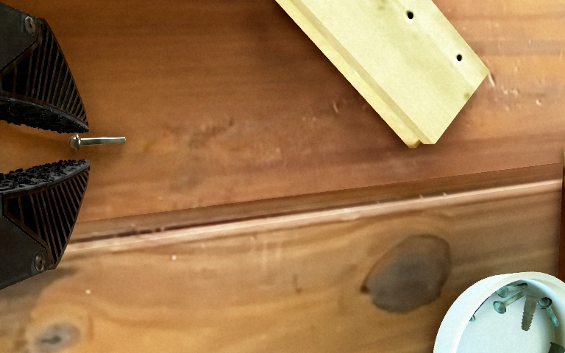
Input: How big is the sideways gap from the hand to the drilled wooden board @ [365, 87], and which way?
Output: 11.5 cm right
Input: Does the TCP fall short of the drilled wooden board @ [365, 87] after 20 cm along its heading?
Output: No
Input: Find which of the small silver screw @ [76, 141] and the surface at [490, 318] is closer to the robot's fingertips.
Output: The small silver screw @ [76, 141]
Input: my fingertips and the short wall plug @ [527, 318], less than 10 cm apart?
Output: No
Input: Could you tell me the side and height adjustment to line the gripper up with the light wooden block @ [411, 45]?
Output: 13.7 cm right and 5.0 cm up
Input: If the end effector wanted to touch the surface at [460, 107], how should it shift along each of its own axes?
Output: 16.5 cm right, 2.0 cm up and 8.8 cm forward
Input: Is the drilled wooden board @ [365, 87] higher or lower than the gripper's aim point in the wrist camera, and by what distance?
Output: 2.9 cm up
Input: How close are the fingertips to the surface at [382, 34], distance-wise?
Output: Approximately 15.0 cm
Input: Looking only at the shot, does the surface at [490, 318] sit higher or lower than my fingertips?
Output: Lower
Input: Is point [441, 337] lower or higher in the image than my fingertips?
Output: Lower
